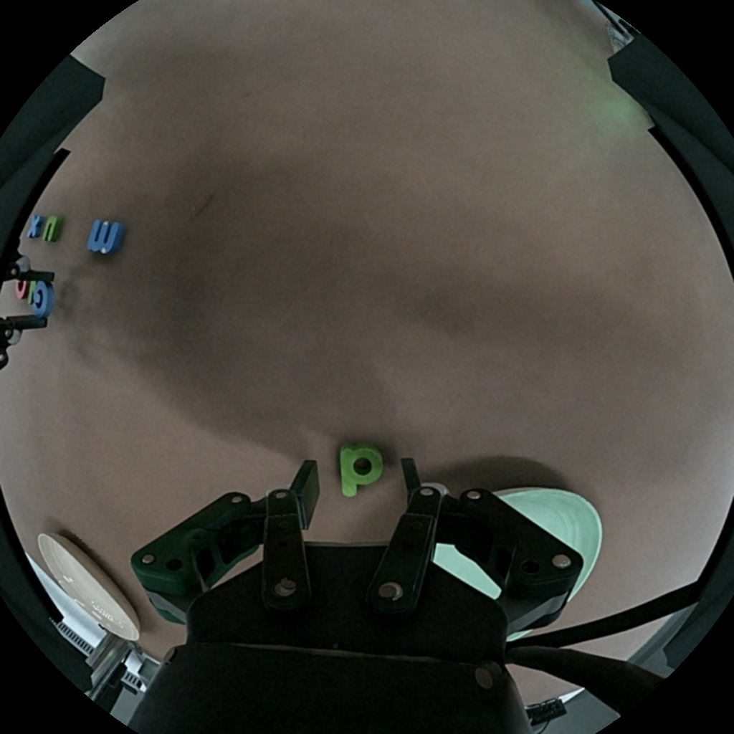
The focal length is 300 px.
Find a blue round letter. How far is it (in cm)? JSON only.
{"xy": [44, 307], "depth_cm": 13.4}
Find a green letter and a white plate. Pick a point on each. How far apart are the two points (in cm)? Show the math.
Green letter: pixel (350, 453), depth ≈ 16.4 cm
White plate: pixel (97, 570), depth ≈ 18.9 cm
Offset in the image plane ≈ 36.9 cm
Depth offset = 18.9 - 16.4 = 2.5 cm
Straight-line distance = √(offset in the image plane² + depth offset²) = √(36.9² + 2.5²) = 37.0 cm
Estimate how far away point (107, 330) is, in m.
0.163
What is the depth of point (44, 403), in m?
0.173
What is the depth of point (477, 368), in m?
0.164
